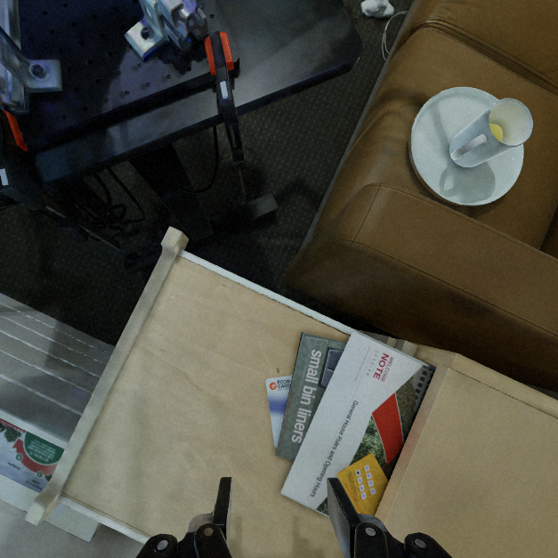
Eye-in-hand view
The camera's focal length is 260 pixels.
how about the dark rectangular packet at 312,362, is it farther than 560 millimeters from the camera
(yes/no) no
how about the white mug at 473,150, is it farther than 300 millimeters from the camera
(yes/no) yes
how about the plastic card at 279,395, is it farther than 200 millimeters from the camera
(yes/no) yes
how about the spot at pixel 359,132, is it farther than 1000 millimeters from the camera
(yes/no) no
how about the spot at pixel 270,198, is it farther than 400 millimeters from the camera
(yes/no) yes
how about the spot at pixel 15,456, is it farther than 200 millimeters from the camera
(yes/no) yes
Estimate the distance that separates the dark rectangular packet at 312,362 and the white mug at 473,150. roughly 554 millimeters
